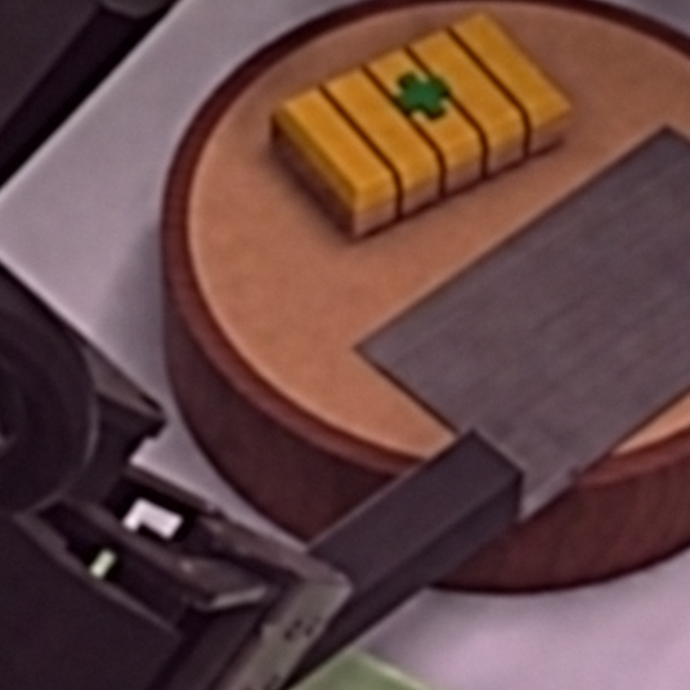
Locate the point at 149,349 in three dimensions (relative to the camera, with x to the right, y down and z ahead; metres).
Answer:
(-0.042, 0.001, 0.794)

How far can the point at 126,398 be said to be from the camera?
1.684 ft

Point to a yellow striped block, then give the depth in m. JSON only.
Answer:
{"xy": [329, 133], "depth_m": 0.765}

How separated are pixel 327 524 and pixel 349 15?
0.122 m

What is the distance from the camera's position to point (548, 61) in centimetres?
80.1

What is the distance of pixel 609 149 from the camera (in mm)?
785

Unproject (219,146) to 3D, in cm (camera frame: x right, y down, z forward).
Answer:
(-2.6, -4.2, 78.2)

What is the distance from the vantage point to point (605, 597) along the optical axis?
75.6cm

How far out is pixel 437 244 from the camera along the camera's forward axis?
76.7 cm

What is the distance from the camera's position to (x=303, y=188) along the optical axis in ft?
2.544

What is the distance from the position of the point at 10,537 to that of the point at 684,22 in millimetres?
388

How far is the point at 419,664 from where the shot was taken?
744 mm

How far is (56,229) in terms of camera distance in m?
0.815

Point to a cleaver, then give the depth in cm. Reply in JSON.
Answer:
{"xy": [666, 313], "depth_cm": 75.4}
